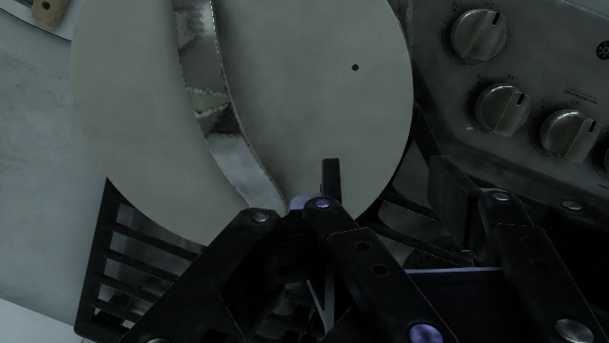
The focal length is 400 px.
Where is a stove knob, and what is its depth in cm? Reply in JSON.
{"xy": [486, 39], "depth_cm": 31.5}
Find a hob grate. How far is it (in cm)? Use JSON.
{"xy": [110, 333], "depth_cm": 45.6}
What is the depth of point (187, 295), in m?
0.086
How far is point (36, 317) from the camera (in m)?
0.516
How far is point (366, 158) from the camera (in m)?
0.232
